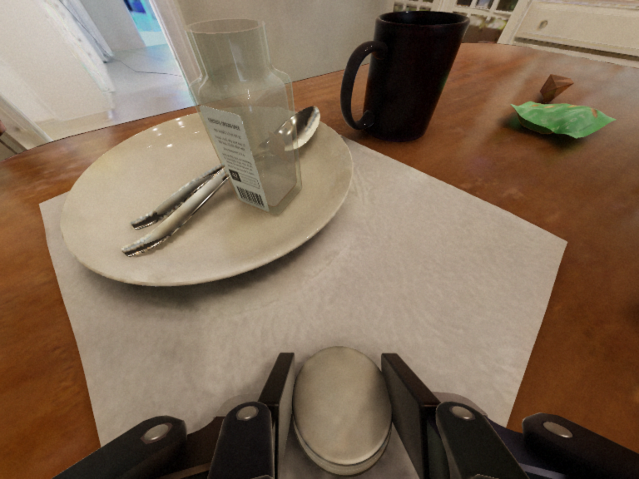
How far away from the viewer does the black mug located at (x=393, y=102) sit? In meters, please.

Around 0.210 m.

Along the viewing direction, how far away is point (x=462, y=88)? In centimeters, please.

Around 33.7 cm.

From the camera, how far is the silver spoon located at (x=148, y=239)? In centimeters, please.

Around 14.3 cm.

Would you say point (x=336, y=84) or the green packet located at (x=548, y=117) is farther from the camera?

Point (x=336, y=84).

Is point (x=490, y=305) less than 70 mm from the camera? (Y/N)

N.

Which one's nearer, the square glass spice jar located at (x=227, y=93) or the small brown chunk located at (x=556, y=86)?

The square glass spice jar.

